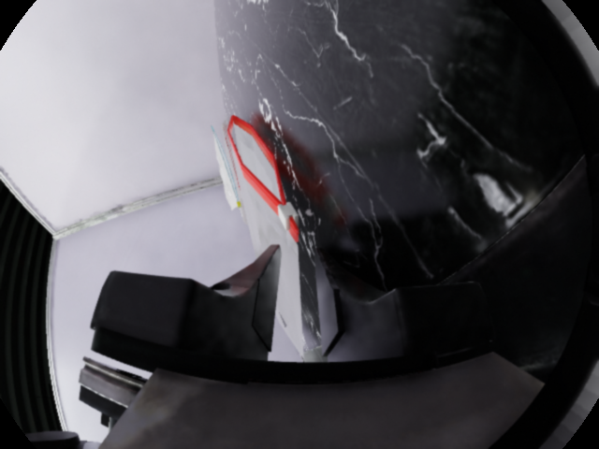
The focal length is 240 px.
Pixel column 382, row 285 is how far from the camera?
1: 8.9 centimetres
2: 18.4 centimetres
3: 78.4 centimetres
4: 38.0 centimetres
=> 1: 8.9 centimetres
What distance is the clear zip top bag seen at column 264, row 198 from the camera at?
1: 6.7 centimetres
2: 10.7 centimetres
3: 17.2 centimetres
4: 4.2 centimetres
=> 3: 17.2 centimetres
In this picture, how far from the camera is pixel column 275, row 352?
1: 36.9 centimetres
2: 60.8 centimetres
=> 2: 60.8 centimetres
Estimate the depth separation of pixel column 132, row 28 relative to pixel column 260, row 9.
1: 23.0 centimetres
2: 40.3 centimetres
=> 1: 23.0 centimetres
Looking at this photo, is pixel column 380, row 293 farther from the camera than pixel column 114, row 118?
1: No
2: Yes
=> 1: No
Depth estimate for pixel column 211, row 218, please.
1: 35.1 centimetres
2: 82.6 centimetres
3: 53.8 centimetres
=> 2: 82.6 centimetres
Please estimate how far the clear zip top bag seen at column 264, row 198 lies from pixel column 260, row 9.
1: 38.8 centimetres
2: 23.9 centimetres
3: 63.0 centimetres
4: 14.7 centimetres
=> 4: 14.7 centimetres
